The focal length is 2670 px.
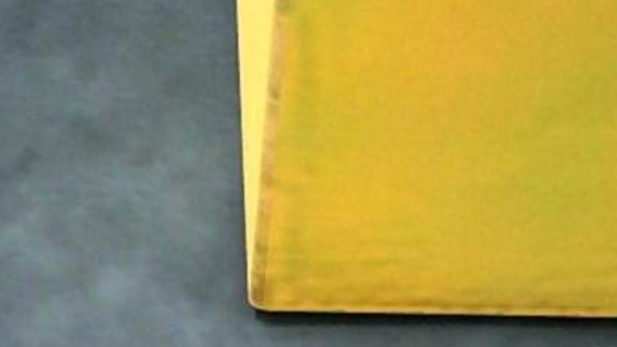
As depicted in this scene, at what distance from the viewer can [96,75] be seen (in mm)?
351

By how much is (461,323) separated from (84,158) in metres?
0.053

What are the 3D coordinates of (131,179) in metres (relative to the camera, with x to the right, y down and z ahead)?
(-0.022, 0.001, 0.337)

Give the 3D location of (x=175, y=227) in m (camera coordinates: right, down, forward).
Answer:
(-0.017, 0.007, 0.332)

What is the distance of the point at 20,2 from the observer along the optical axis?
36.0 centimetres

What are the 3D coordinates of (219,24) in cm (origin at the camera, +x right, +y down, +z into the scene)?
(-1.2, -2.0, 36.1)

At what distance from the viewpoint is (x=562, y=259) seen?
316 millimetres

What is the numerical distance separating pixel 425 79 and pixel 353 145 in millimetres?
12

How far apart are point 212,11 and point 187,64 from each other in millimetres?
12

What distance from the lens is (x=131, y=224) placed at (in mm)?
332

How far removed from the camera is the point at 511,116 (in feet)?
0.984

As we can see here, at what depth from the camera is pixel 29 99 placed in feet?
1.137

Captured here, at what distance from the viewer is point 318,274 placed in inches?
12.43

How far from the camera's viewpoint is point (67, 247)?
0.328m

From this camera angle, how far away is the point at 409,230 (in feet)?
1.022

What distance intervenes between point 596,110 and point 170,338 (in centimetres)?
5.9
